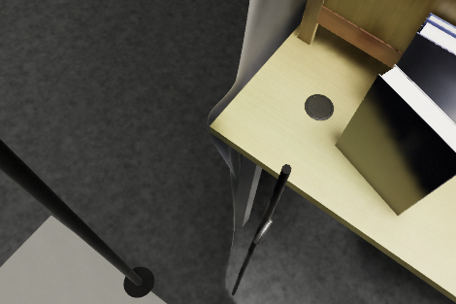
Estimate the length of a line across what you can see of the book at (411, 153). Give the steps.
Actual span ~ 17.2 cm
Edges: (360, 103), (442, 184)
Span in the image = sqrt((442 - 360)**2 + (184 - 103)**2) = 115 px
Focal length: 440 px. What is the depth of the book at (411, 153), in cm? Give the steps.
Distance from the camera = focal length * actual span / span in the image = 440 * 17.2 / 115 = 65.8 cm
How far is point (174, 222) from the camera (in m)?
1.460
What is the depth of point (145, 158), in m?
1.546
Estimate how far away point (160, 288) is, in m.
1.363
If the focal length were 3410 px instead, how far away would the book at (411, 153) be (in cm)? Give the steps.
Distance from the camera = focal length * actual span / span in the image = 3410 * 17.2 / 115 = 510.0 cm
